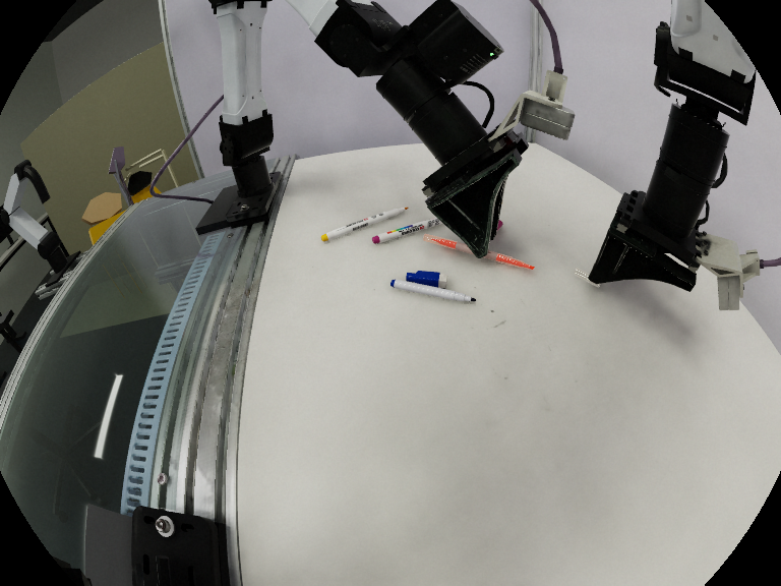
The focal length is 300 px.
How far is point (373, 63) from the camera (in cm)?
21.2
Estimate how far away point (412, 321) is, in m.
0.266
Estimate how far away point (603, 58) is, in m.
0.405
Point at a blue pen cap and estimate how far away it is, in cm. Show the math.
Pixel: (436, 282)
Edge pixels: (406, 273), (447, 281)
Size in pixels = √((447 - 406)² + (281 - 273)²) = 42 px
True size ≈ 4.1 cm
Depth = focal length · true size / size in pixels = 300 · 4.1 / 42 = 29.3 cm
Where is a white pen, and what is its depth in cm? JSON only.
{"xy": [405, 231], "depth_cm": 36.4}
